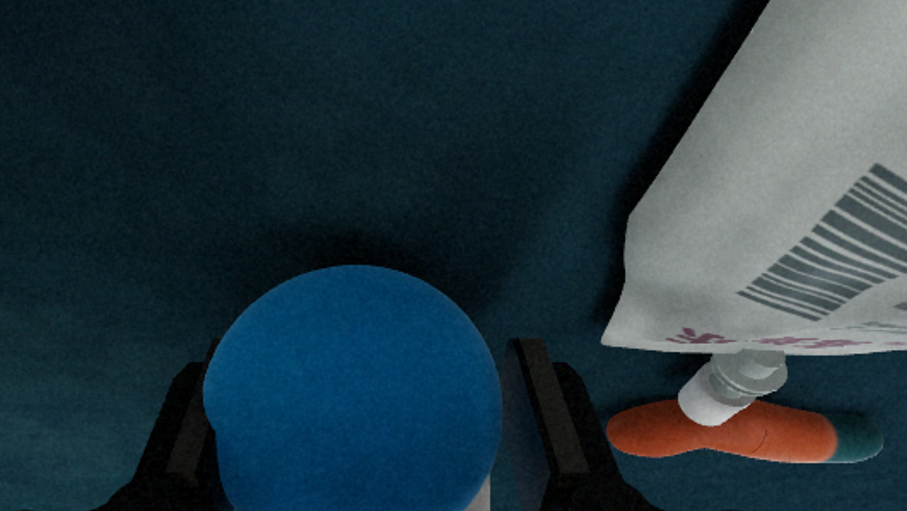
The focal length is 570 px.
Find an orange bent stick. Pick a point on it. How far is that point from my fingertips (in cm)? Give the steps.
Where the fingertips would meet: at (378, 374), depth ≈ 12.9 cm
Orange bent stick: at (825, 433), depth ≈ 19.6 cm
Ahead = object depth - fingertip depth = 19.6 - 12.9 = 6.7 cm
Right of the fingertips ≈ 15.3 cm
Down from the fingertips ≈ 2.8 cm
Straight-line distance = √(ahead² + right² + down²) = √(6.7² + 15.3² + 2.8²) = 16.9 cm
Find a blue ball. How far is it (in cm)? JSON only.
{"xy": [378, 445], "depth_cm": 9.2}
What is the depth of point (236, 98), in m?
0.094
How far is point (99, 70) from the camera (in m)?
0.090
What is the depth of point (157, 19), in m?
0.083
